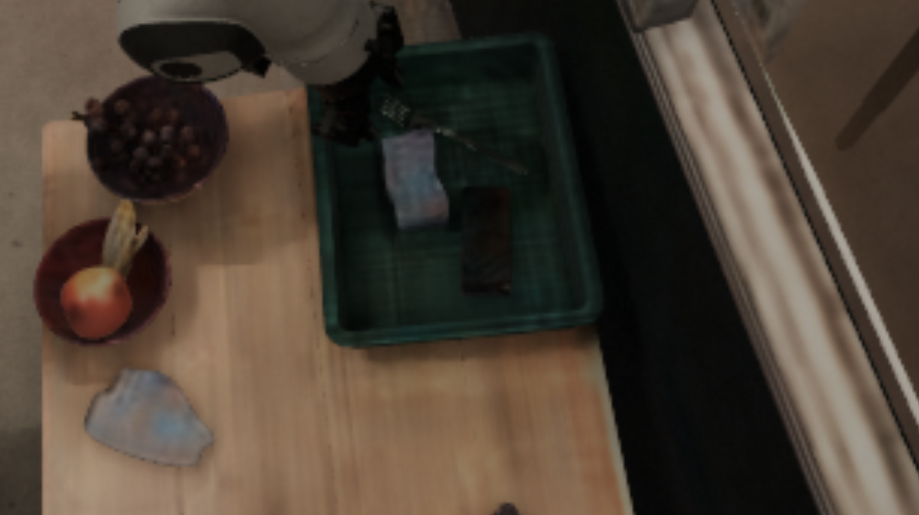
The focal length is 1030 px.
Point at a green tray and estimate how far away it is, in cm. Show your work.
Pixel: (366, 299)
Edge pixels: (316, 205), (581, 177)
Span in pixels = sqrt((581 - 316)^2 + (205 - 177)^2) = 266 px
Actual span: about 27.4 cm
Distance from the camera = focal length * actual span / span in pixels = 1030 * 27.4 / 266 = 106.1 cm
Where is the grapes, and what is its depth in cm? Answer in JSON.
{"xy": [167, 127], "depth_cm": 115.7}
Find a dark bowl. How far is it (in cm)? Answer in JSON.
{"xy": [212, 140], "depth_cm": 117.4}
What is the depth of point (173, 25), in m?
0.752
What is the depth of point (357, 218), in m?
1.146
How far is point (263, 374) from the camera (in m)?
1.095
